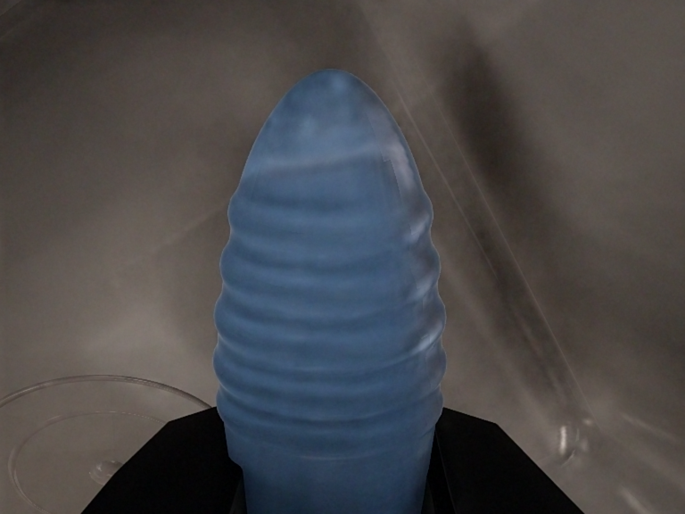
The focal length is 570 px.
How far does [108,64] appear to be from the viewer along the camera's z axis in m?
0.08

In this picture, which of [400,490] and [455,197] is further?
[455,197]

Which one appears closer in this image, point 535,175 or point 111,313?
point 535,175

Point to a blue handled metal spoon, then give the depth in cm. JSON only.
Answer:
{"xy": [304, 253], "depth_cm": 4.7}

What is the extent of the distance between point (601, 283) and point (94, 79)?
7.6 cm

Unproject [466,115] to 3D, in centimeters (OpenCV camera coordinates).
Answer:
(1.7, -1.9, 7.8)

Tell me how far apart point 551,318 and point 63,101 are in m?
0.09

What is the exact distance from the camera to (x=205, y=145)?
0.287 ft

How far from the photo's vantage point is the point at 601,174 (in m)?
0.06

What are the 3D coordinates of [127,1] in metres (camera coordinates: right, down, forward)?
(-0.028, -0.034, 0.075)

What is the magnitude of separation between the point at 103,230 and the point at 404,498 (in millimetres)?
63

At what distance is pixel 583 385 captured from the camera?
0.395 ft

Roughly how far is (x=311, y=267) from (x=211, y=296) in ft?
0.19

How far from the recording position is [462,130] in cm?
8.3

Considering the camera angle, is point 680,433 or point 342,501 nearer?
point 342,501

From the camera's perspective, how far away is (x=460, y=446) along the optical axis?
0.07 meters

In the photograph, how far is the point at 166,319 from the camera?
104 mm

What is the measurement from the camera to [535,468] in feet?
0.20
